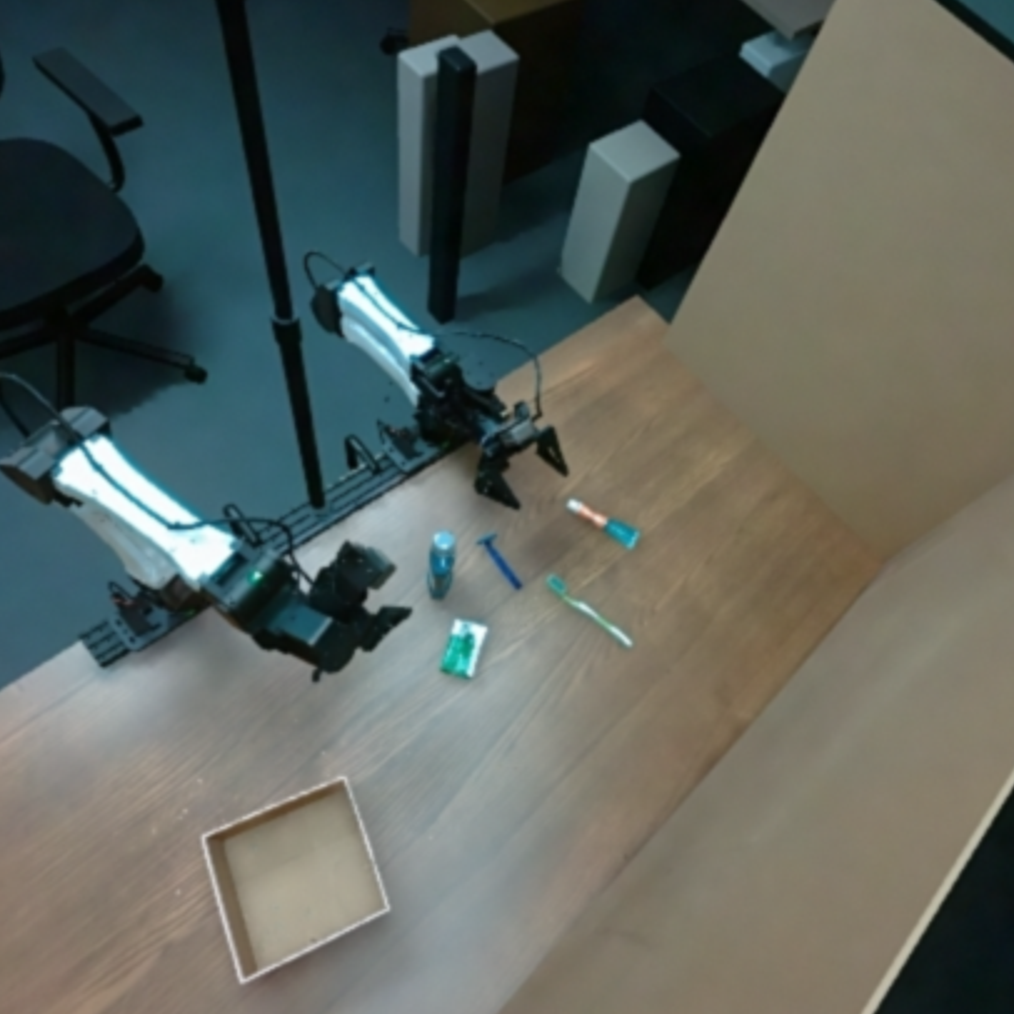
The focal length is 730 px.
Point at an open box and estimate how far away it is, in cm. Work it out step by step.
Pixel: (275, 867)
Opposite edges: (264, 809), (319, 944)
Apparent size = √((319 - 264)² + (944 - 809)²) = 146 px
Actual size ≈ 20.2 cm
Distance = focal length × actual size / apparent size = 730 × 20.2 / 146 = 101.0 cm
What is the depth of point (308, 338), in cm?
226.8
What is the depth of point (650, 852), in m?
1.079
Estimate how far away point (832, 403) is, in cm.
137.1
